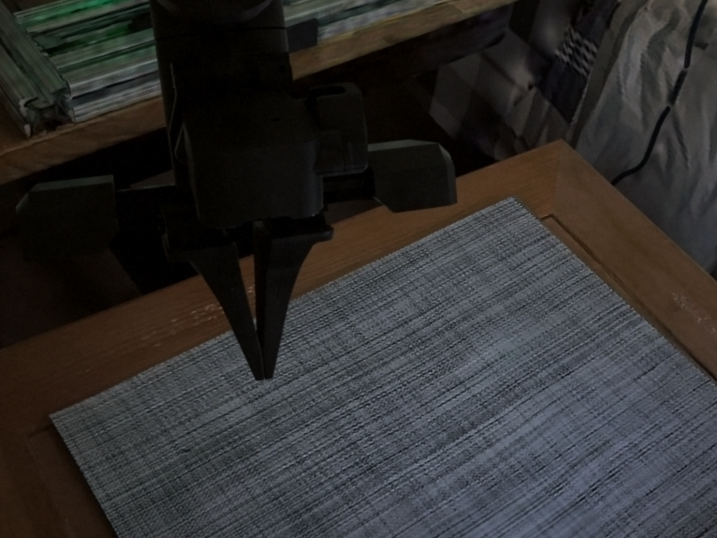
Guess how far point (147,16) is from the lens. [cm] 77.1 cm
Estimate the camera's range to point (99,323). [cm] 71.4 cm
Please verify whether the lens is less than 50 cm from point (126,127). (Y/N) N
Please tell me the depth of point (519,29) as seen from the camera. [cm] 121.3 cm
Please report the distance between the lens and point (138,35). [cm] 73.6 cm
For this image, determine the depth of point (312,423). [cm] 67.3 cm
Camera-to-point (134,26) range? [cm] 76.8 cm
